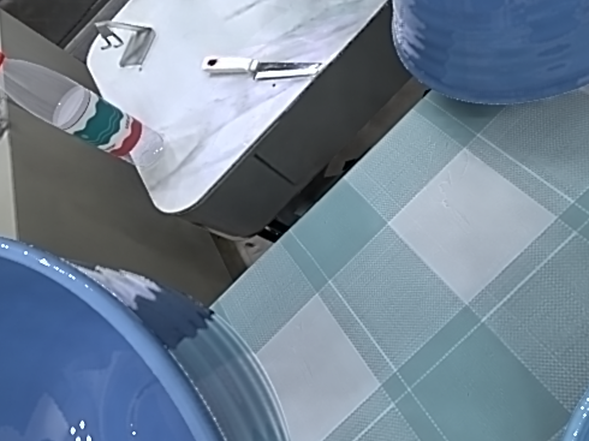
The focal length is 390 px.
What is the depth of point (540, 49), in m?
0.194
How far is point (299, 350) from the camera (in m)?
0.280
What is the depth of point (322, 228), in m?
0.309
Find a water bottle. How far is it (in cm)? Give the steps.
Location: (93, 125)
Edge pixels: (54, 125), (75, 82)
Apparent size = sqrt((75 - 54)**2 + (125 - 82)**2) = 48 px
Physical size ~ 6.0 cm
Depth = focal length * physical size / apparent size = 390 * 6.0 / 48 = 48.8 cm
